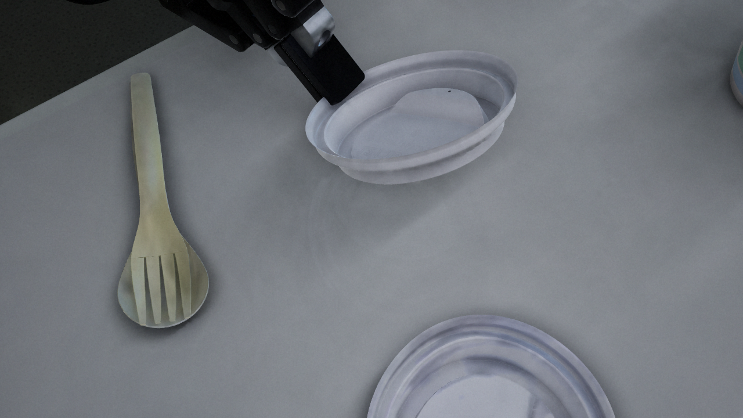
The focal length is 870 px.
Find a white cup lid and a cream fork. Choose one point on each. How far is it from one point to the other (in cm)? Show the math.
White cup lid: at (466, 100), depth ~ 38.0 cm
Cream fork: at (159, 229), depth ~ 37.6 cm
Difference across the image ~ 14.4 cm
Depth difference = 38.0 - 37.6 = 0.4 cm
Total distance = sqrt(difference across the image**2 + depth difference**2) = sqrt(14.4**2 + 0.4**2) = 14.4 cm
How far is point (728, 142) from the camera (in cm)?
43.3
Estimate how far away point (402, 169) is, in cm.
34.7
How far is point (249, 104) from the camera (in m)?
0.434
